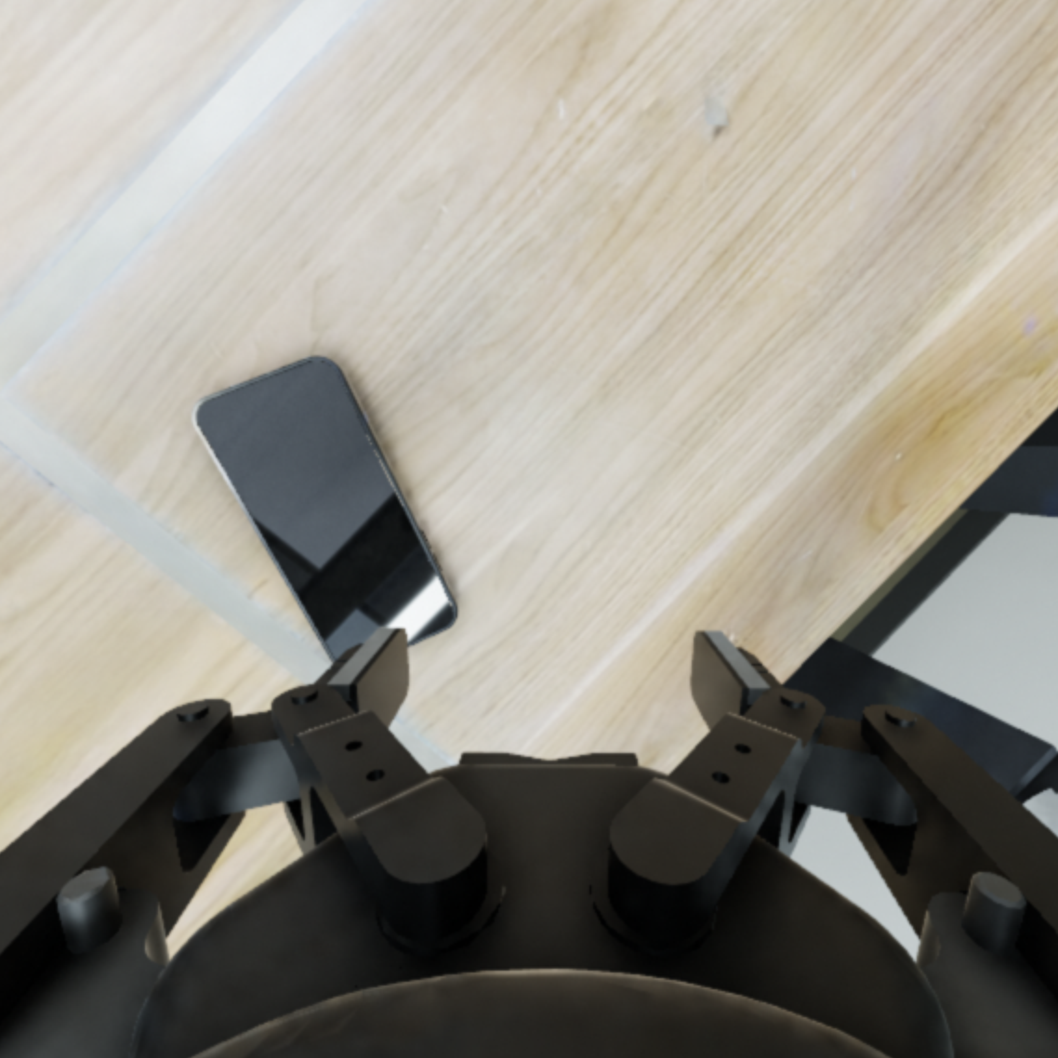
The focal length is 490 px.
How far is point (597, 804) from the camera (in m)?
0.074
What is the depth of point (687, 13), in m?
0.268
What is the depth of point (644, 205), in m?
0.282
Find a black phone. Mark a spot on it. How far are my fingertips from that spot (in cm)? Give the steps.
Where the fingertips would meet: at (550, 651), depth: about 15.3 cm
Black phone: at (322, 551), depth: about 27.1 cm
Ahead = object depth - fingertip depth = 27.1 - 15.3 = 11.8 cm
Right of the fingertips: about -12.8 cm
Down from the fingertips: about -3.0 cm
Total distance = sqrt(ahead^2 + right^2 + down^2) = sqrt(11.8^2 + (-12.8)^2 + (-3.0)^2) = 17.7 cm
